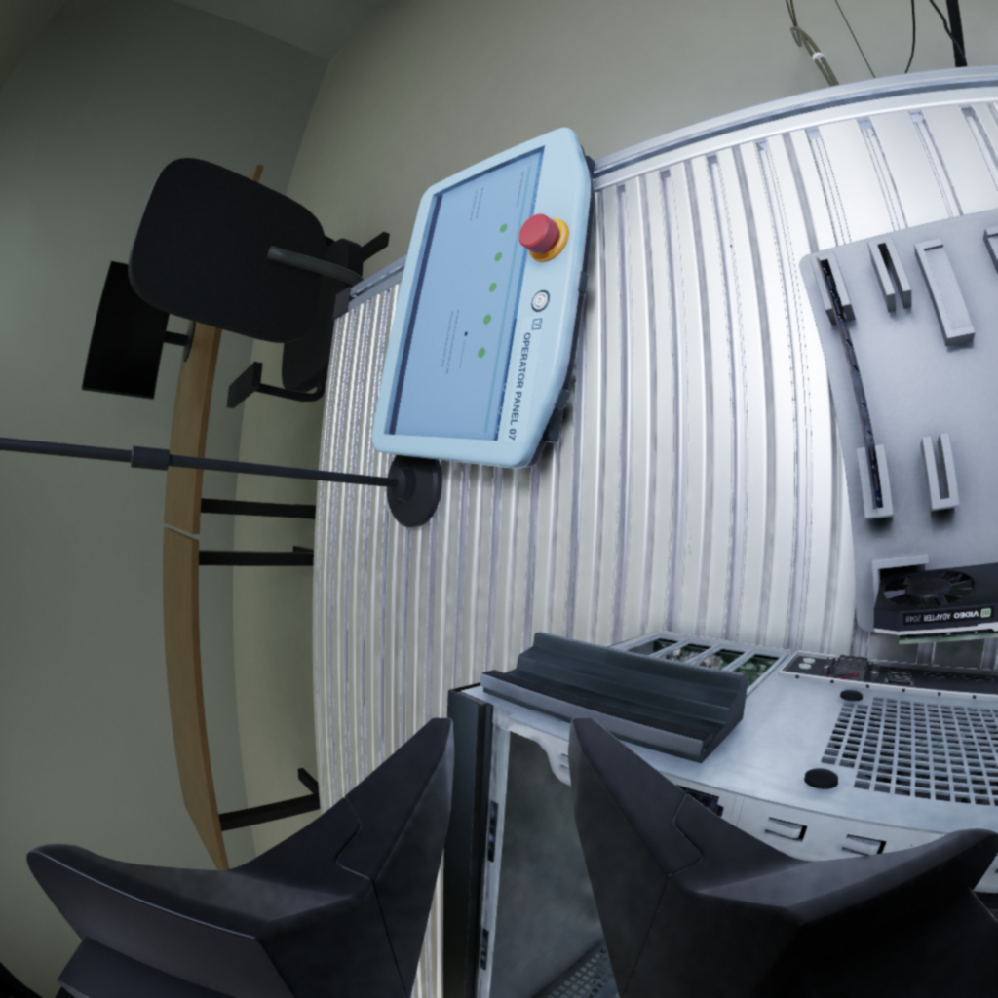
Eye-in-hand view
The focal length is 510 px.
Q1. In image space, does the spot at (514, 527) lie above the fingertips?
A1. yes

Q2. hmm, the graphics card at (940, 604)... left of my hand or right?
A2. right

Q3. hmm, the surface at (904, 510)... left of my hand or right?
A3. right

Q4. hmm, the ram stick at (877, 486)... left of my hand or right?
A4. right

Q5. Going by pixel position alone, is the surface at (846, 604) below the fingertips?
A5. no

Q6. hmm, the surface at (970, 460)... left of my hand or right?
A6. right

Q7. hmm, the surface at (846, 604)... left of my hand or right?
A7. right

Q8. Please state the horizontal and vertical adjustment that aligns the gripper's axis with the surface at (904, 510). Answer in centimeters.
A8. 20.6 cm to the right; 2.5 cm up

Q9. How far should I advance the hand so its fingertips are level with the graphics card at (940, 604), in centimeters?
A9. 4.6 cm

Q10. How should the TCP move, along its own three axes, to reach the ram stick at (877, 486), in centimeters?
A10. 18.1 cm to the right; 3.8 cm up; 10.9 cm forward

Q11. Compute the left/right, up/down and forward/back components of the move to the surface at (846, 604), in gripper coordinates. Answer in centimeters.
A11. 18.7 cm to the right; 3.0 cm down; 12.7 cm forward

